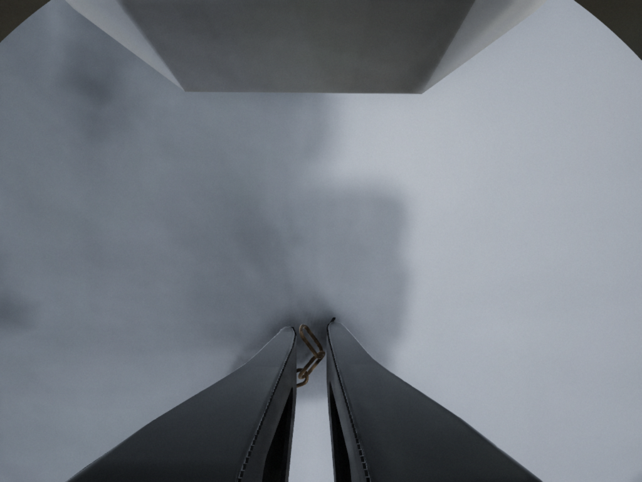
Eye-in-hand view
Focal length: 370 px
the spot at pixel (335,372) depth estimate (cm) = 7.3
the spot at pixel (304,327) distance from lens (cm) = 10.7
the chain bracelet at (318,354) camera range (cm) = 10.7
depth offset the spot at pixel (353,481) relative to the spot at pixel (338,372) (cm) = -2.0
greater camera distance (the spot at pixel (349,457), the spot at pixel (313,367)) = spot at pixel (313,367)
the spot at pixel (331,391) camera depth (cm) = 9.4
